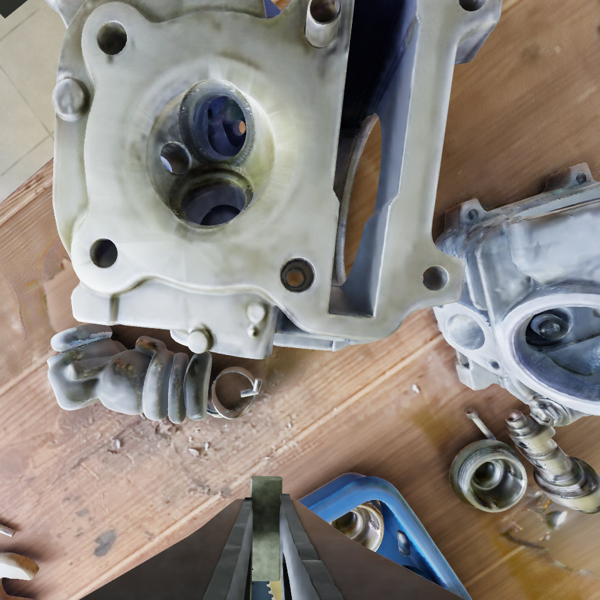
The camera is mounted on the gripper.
teleop check: sideways distance from claw to the intake elbow at pixel column 174, row 380?
1) right 4.7 centimetres
2) left 4.7 centimetres
2
teleop check: sideways distance from claw to the hollow round metal cup at pixel column 497, row 482?
1) left 16.1 centimetres
2) right 16.1 centimetres
2
teleop check: sideways distance from claw to the camshaft at pixel column 563, row 478?
1) left 18.7 centimetres
2) right 18.7 centimetres
2
What is the forward (approach-axis) distance from the jaw tips to the camshaft at pixel column 563, row 478?
1) 9.2 centimetres
2) 23.7 centimetres
3) 14.8 centimetres
4) 5.7 centimetres
1
